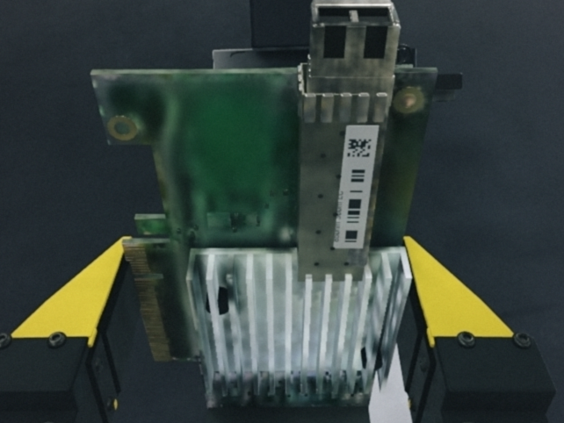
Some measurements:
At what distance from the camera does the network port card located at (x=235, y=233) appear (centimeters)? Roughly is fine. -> 13
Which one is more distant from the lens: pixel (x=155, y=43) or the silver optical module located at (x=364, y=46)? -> pixel (x=155, y=43)
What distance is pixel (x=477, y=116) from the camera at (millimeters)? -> 409
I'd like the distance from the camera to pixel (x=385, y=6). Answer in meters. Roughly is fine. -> 0.09
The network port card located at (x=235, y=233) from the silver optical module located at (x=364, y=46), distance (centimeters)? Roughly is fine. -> 6
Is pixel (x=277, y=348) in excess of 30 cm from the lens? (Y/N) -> N
